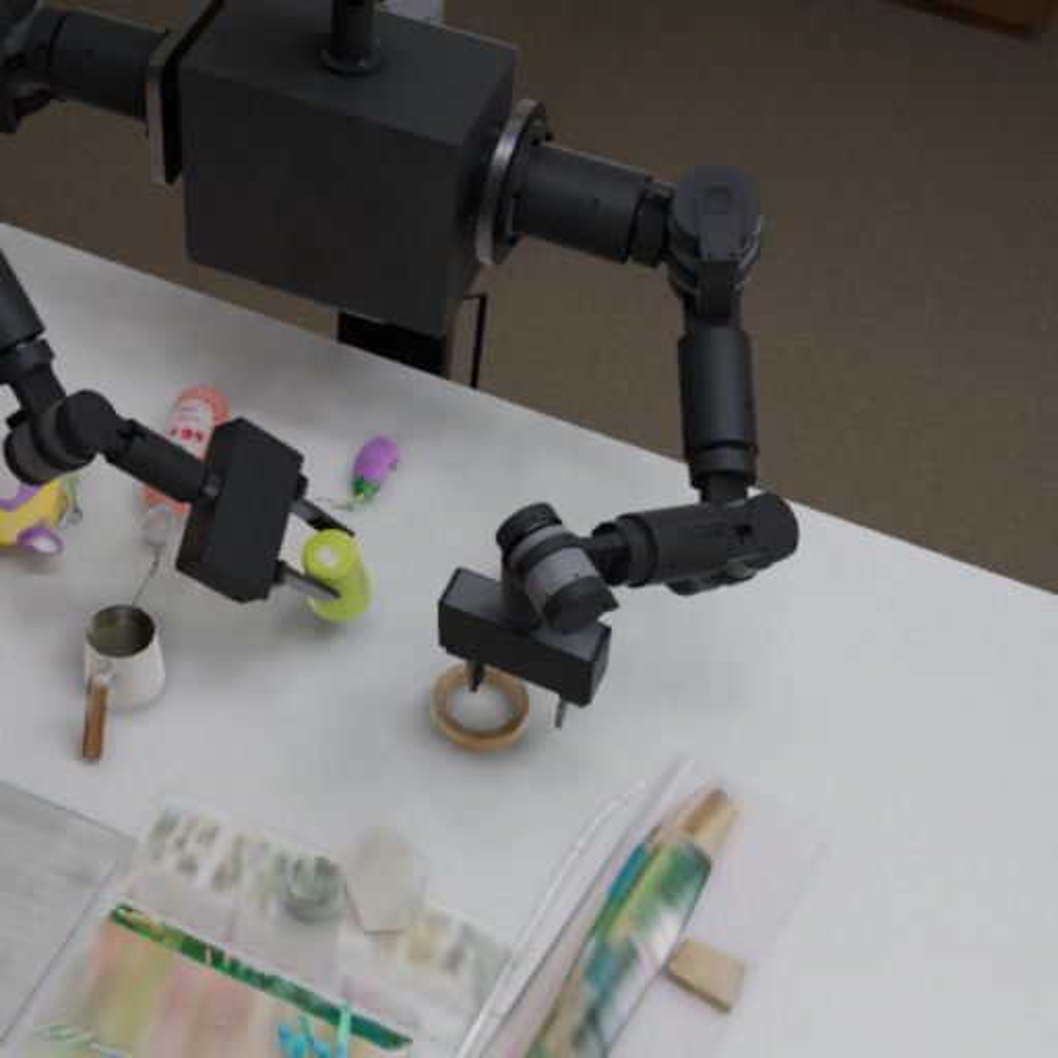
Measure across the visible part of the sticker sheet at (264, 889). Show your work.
Physical size ≈ 36.5 cm
Edge pixels: (142, 833), (489, 994)
Size in the image = √((489 - 142)² + (994 - 833)²) = 383 px
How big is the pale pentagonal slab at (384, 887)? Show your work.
Physical size ≈ 8.5 cm
Edge pixels: (349, 855), (412, 913)
Size in the image = √((412 - 349)² + (913 - 855)²) = 86 px
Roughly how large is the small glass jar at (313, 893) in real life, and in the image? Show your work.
Physical size ≈ 6.2 cm
Edge pixels: (313, 855), (313, 923)
Size in the image = 923 - 855 = 68 px
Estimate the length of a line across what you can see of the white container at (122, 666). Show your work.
Physical size ≈ 7.3 cm
Edge pixels: (84, 653), (160, 654)
Size in the image = √((160 - 84)² + (654 - 653)²) = 76 px
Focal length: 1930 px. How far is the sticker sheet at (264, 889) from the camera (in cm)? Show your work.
Depth = focal length × physical size / size in the image = 1930 × 36.5 / 383 = 183.9 cm
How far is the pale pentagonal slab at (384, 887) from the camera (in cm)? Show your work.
Depth = focal length × physical size / size in the image = 1930 × 8.5 / 86 = 190.8 cm
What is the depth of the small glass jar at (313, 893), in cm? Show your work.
Depth = focal length × physical size / size in the image = 1930 × 6.2 / 68 = 176.0 cm
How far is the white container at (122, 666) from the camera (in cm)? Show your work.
Depth = focal length × physical size / size in the image = 1930 × 7.3 / 76 = 185.4 cm
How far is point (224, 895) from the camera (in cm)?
180.7
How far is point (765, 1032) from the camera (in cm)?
177.3
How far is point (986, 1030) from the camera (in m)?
1.80
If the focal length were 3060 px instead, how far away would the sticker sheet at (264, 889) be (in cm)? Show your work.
Depth = focal length × physical size / size in the image = 3060 × 36.5 / 383 = 291.6 cm
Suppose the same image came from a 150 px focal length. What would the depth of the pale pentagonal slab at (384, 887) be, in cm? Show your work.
Depth = focal length × physical size / size in the image = 150 × 8.5 / 86 = 14.8 cm
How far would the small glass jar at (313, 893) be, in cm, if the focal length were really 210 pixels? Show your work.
Depth = focal length × physical size / size in the image = 210 × 6.2 / 68 = 19.1 cm
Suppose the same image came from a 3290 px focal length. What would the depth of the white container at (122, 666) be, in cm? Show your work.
Depth = focal length × physical size / size in the image = 3290 × 7.3 / 76 = 316.0 cm
